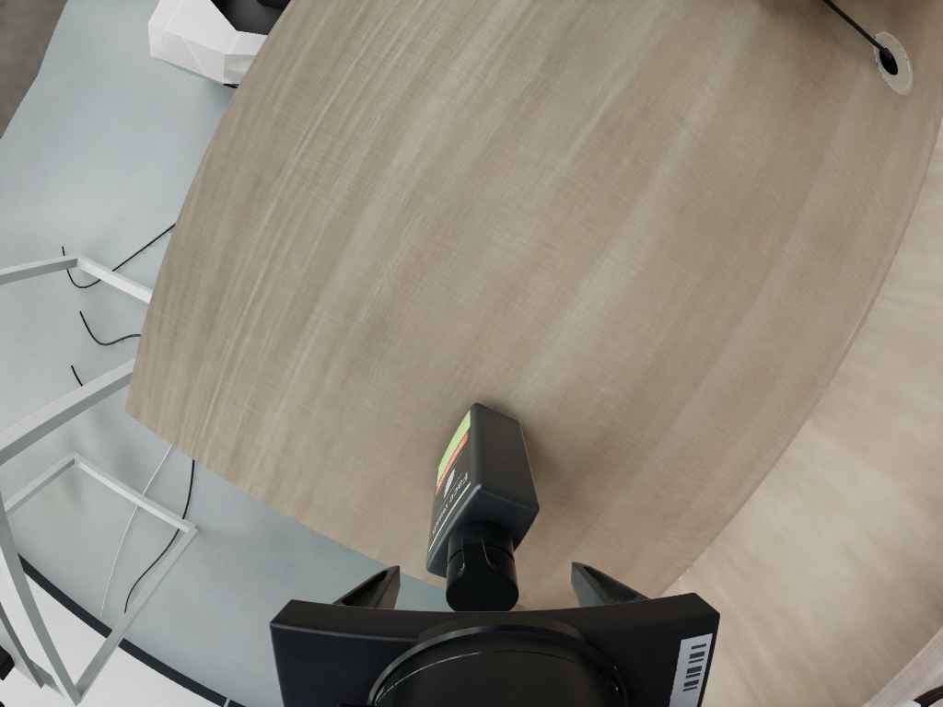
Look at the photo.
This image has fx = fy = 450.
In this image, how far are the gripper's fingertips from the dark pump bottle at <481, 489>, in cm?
4.2 centimetres in a straight line.
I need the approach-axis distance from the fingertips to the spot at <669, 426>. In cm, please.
12.4 centimetres more.
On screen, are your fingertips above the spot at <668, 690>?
Yes.
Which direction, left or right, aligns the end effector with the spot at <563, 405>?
Pretty sure it's right.
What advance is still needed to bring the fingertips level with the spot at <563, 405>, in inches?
Roughly 4.6 inches ahead of the tips.
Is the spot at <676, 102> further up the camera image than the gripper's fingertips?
Yes.
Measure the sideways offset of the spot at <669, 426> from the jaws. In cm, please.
Probably 13.4 centimetres right.
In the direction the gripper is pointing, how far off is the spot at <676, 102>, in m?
Something like 0.041 metres.
